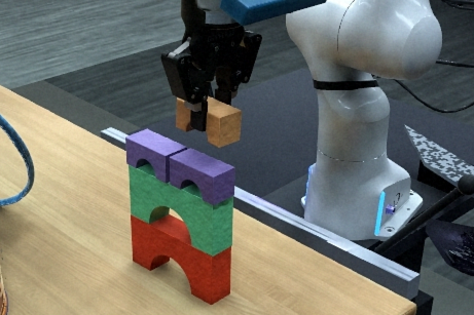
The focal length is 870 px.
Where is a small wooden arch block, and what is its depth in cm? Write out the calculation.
Pixel: (218, 121)
Opposite edges: (222, 146), (224, 103)
Size in pixels = sqrt((224 - 222)^2 + (146 - 103)^2) = 43 px
Real size ≈ 5.2 cm
Depth = focal length * real size / size in pixels = 870 * 5.2 / 43 = 105.2 cm
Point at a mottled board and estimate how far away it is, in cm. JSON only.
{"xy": [430, 150], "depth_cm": 159.5}
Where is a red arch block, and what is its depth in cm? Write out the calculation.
Pixel: (202, 278)
Opposite edges: (131, 228), (230, 280)
Size in pixels = sqrt((230 - 131)^2 + (280 - 228)^2) = 112 px
Real size ≈ 15.4 cm
Depth = focal length * real size / size in pixels = 870 * 15.4 / 112 = 119.6 cm
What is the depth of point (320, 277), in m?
1.16
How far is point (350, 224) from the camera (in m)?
1.42
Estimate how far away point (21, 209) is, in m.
1.31
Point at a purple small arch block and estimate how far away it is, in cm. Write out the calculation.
Pixel: (147, 151)
Opposite edges: (145, 165), (160, 134)
Size in pixels = sqrt((160 - 145)^2 + (165 - 134)^2) = 34 px
Real size ≈ 4.5 cm
Depth = focal length * real size / size in pixels = 870 * 4.5 / 34 = 115.1 cm
